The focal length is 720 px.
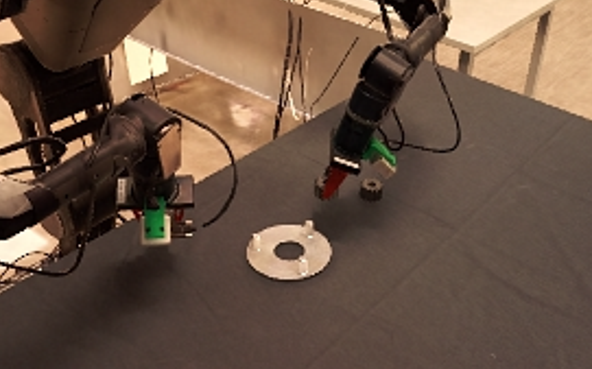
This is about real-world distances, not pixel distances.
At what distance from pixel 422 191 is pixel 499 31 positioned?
3.998 ft

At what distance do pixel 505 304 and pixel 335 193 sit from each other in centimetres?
33.4

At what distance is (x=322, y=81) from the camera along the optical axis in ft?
8.066

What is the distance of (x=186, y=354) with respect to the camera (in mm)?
1012

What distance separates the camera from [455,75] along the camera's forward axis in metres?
1.752

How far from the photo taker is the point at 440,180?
1.370 metres

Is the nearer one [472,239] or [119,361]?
[119,361]

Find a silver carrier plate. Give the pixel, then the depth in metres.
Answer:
(282,234), 1.216 metres

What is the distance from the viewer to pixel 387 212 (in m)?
1.282

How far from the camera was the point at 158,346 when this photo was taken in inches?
40.38

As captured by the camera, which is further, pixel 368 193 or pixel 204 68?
pixel 204 68

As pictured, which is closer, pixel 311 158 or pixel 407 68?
pixel 407 68

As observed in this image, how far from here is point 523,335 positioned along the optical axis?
103.7 cm

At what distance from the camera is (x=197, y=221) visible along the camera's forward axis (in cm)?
125.7

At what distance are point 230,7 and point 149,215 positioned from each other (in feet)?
5.541

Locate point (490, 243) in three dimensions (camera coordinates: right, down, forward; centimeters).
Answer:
(33.5, 10.2, 121.2)

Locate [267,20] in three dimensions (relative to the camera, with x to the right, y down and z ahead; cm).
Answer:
(-9.5, -56.6, 249.0)

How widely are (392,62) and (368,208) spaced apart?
32.0cm
